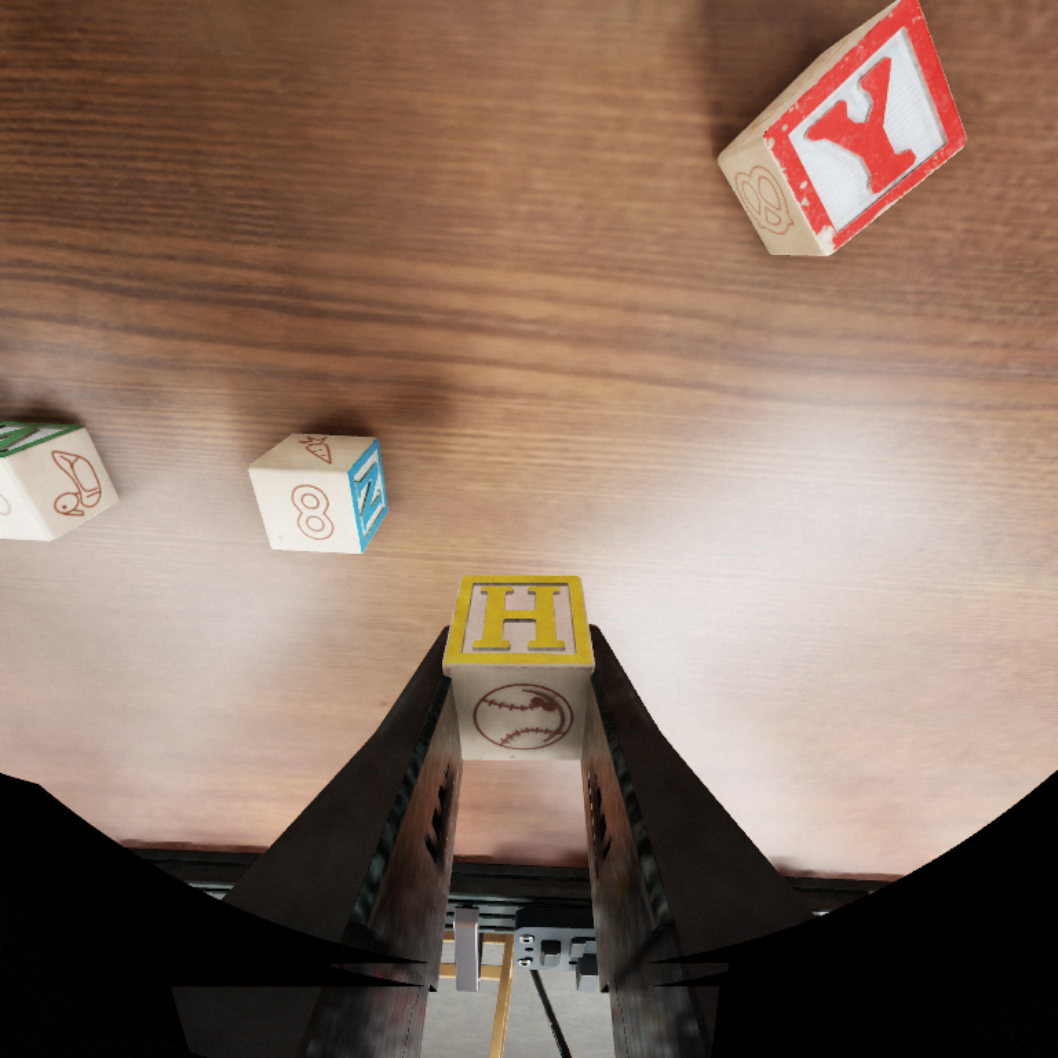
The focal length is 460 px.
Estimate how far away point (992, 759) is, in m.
0.25
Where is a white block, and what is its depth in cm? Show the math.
Pixel: (510, 650)
Endpoints: (518, 575), (518, 760)
Size in the image = 760 - 575 = 185 px
True size ≈ 4.1 cm
Distance from the camera = focal length × true size / size in the image = 460 × 4.1 / 185 = 10.2 cm
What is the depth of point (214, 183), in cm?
12.6
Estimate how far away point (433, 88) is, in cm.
11.5
